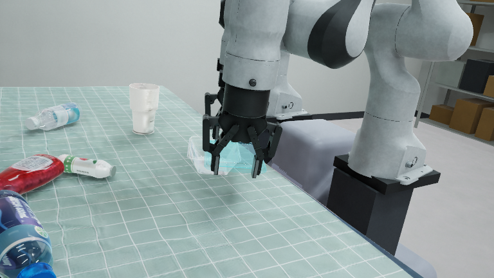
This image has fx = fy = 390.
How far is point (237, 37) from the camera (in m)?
0.58
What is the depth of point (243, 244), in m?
0.63
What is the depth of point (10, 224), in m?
0.50
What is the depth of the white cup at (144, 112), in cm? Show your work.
True span ≈ 14.4 cm
Edges: (144, 83), (144, 134)
Span in the image = 134 - 83 = 51 px
Distance = focal length × true span / span in the image = 390 × 14.4 / 51 = 110.1 cm
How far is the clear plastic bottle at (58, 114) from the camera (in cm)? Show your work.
True span ≈ 5.3 cm
Edges: (56, 106), (62, 125)
Span in the image = √((62 - 56)² + (125 - 106)²) = 20 px
Distance = focal length × true span / span in the image = 390 × 5.3 / 20 = 103.3 cm
